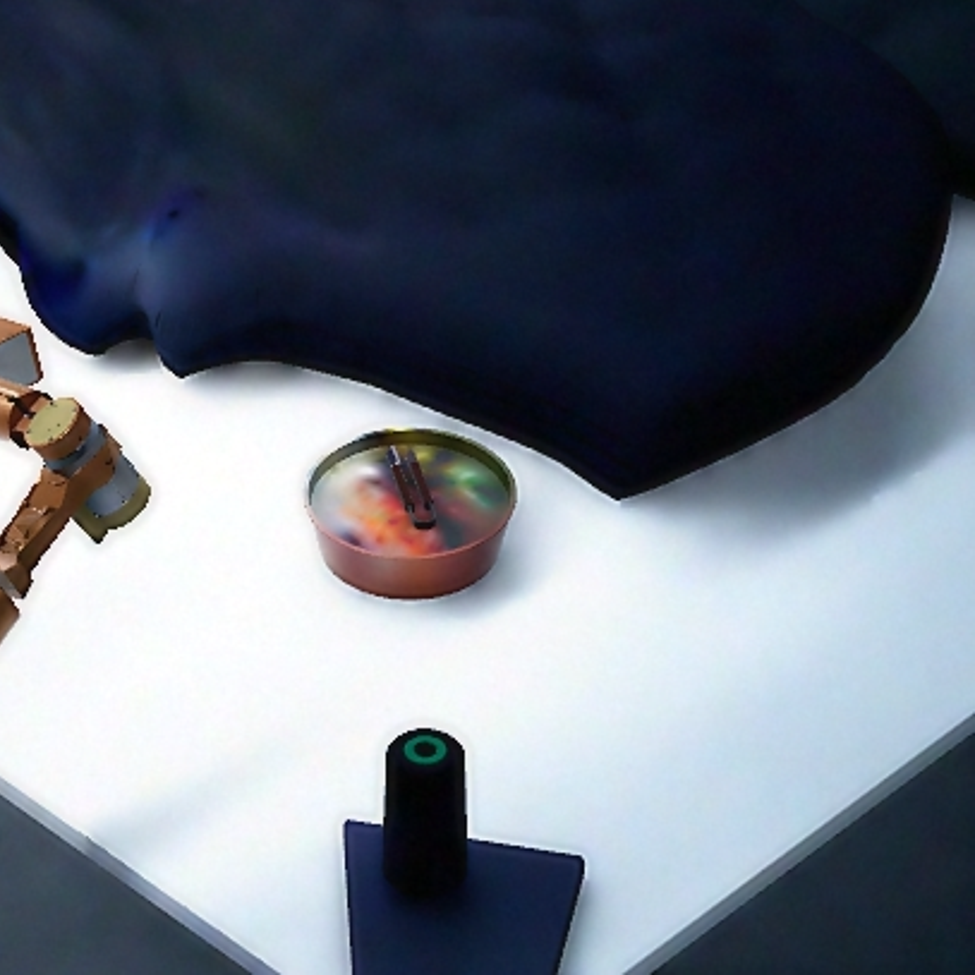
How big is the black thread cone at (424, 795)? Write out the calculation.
Actual span ≈ 12.1 cm
Edge pixels: (424, 728), (424, 897)
Span in the image = 897 − 728 = 169 px
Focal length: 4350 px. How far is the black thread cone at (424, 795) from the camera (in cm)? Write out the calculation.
Distance from the camera = focal length × actual span / span in the image = 4350 × 12.1 / 169 = 311.4 cm
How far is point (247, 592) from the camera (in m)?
3.343
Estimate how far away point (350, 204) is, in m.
3.493
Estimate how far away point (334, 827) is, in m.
3.121
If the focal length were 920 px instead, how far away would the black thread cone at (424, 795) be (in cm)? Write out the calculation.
Distance from the camera = focal length × actual span / span in the image = 920 × 12.1 / 169 = 65.9 cm
